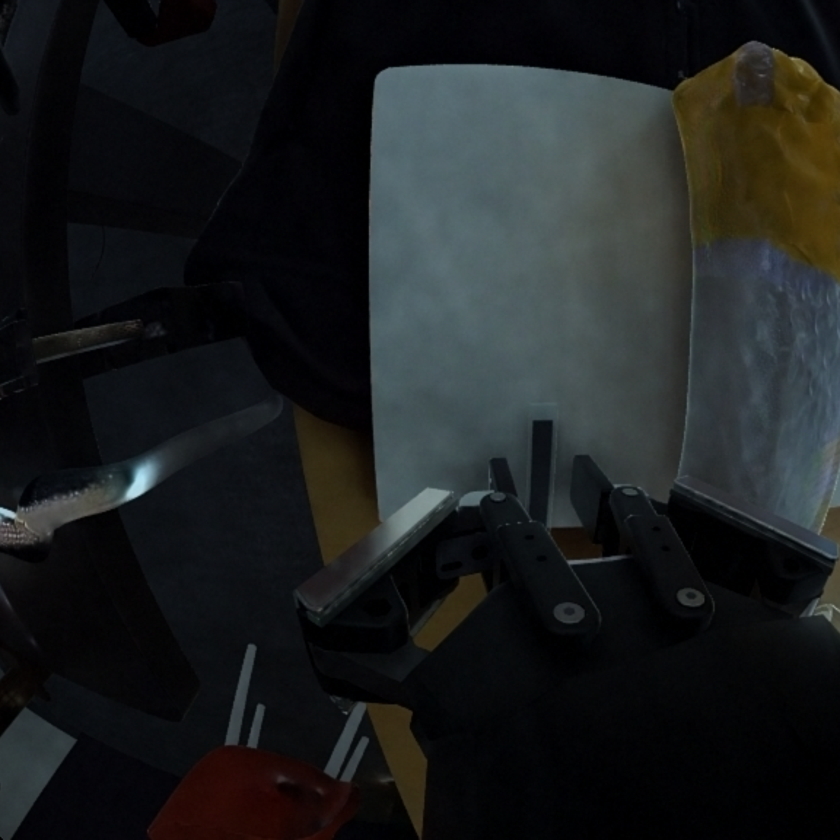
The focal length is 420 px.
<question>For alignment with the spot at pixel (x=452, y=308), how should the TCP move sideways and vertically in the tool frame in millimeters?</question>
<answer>Left 36 mm and up 67 mm</answer>
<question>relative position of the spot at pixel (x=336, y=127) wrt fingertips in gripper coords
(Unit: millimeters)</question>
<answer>Left 85 mm, up 147 mm and forward 10 mm</answer>
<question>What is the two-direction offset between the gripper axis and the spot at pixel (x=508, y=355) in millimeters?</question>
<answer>Left 15 mm and up 49 mm</answer>
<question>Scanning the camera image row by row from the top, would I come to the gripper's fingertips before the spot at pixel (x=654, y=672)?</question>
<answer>Yes</answer>
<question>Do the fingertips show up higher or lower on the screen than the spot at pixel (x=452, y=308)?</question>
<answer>Lower</answer>
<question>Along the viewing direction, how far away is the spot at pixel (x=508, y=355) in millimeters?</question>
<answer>162 mm</answer>
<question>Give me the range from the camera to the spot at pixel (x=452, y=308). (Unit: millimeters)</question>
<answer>157 mm</answer>
